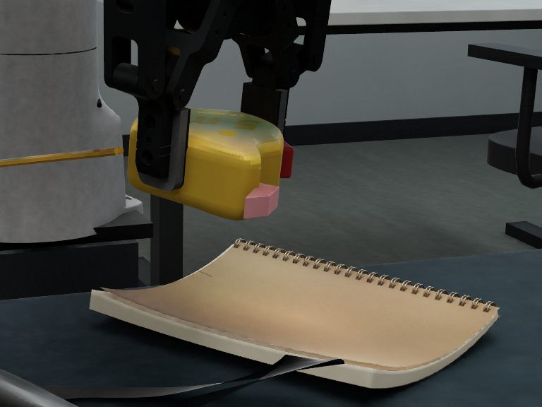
Does the point at <99, 235> or the brown spiral notebook at <385, 325> sit farther from the camera?

The point at <99, 235> is further away.

camera to the point at <252, 304> distance pls
[cm]

Around 84.6 centimeters.

How far from the camera would you say the point at <494, 357> is in cm?

It's roughly 78.8 centimeters from the lens.

Give me the direct distance from the point at <175, 166> to the brown spiral notebook at <385, 325>. [cm]

approx 27.4 centimeters

what depth is the point at <327, 319> at
[cm]

That's 82.2 centimeters.

The point at <146, 168> is how far from the camera in cm?

Its depth is about 57.9 centimeters.

